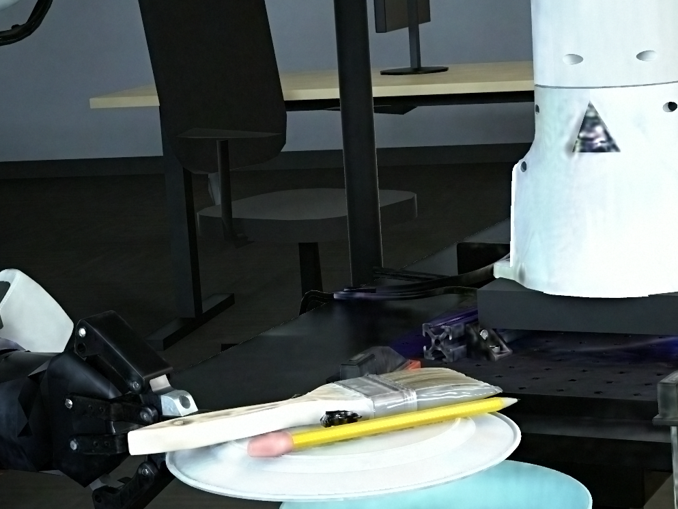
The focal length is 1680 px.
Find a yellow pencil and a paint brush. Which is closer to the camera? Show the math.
Yellow pencil: pixel (279, 447), depth ≈ 84.1 cm
Paint brush: pixel (401, 383), depth ≈ 92.7 cm
Compare the depths: 84.1 < 92.7
Closer: yellow pencil
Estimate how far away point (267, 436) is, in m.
0.842
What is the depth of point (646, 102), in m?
1.112
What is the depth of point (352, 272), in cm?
161.8
